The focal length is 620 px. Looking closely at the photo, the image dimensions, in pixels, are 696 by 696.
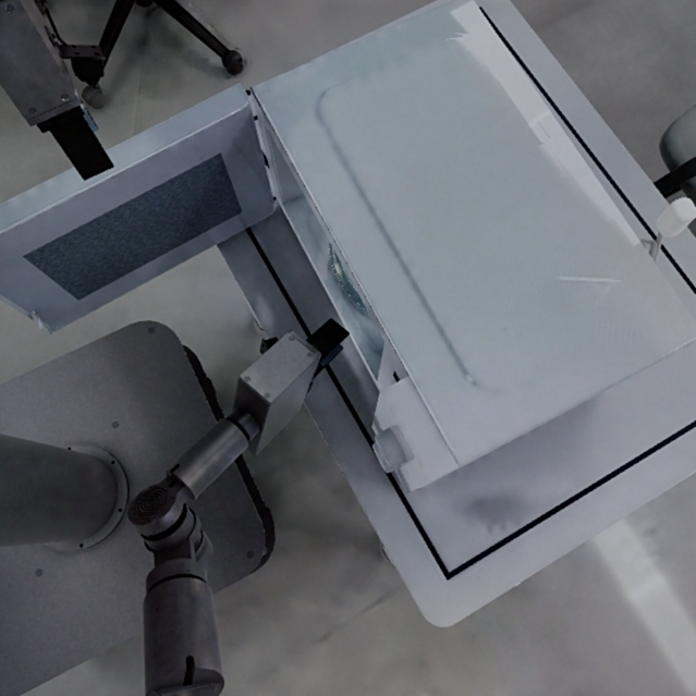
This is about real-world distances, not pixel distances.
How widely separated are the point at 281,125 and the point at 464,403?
1.114ft

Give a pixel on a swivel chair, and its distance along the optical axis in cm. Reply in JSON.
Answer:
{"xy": [109, 40], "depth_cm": 177.5}

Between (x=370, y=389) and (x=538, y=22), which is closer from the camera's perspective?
(x=370, y=389)

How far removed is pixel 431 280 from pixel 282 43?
1.604 m

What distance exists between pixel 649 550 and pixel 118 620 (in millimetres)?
1218

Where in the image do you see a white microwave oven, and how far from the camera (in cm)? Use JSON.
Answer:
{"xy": [441, 265], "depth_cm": 59.9}

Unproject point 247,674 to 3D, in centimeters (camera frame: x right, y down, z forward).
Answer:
(-23.4, 76.3, 144.9)

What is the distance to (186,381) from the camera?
1204 millimetres

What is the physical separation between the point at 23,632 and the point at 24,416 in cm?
38.4

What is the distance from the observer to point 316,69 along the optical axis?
66.0 centimetres

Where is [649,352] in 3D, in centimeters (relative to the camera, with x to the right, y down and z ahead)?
(28.0, 0.4, 57.7)

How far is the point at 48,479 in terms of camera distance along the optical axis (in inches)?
34.60

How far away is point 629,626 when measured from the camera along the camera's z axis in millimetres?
1471

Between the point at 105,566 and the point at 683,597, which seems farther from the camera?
the point at 683,597

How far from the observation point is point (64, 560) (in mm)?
1119

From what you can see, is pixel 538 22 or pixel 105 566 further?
pixel 538 22

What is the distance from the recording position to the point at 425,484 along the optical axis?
1.881 ft

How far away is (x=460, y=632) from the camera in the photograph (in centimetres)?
147.0

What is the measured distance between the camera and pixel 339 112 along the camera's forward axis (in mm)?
644
